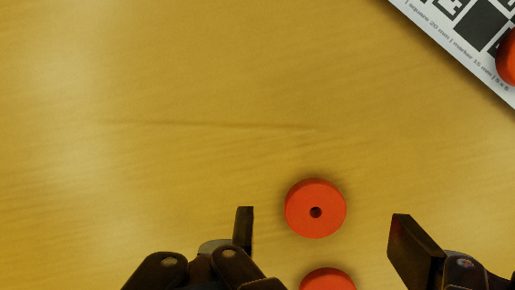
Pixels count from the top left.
Please report the distance between the fingertips and the red disc near x=311, y=191. I need it in millimeters. Use a full sentence. Answer: The gap between the jaw tips and the red disc near x=311, y=191 is about 44 mm.
Find how much the point at x=359, y=27 is above or below the end effector axis, per the wrist camera. I need it in millimeters. Use a full sentence. Answer: In the eye-in-hand camera, the up/down gap between the gripper's aim and the point at x=359, y=27 is 89 mm up.
Is the point at x=499, y=152 less than 80 mm from where the fingers end? Return a boolean. Answer: false
What advance is still needed to bring the fingertips level with the point at x=359, y=27? I need it in millimeters. Use a full sentence. Answer: In the gripper's forward direction, the gap from the tips to the point at x=359, y=27 measures 55 mm.
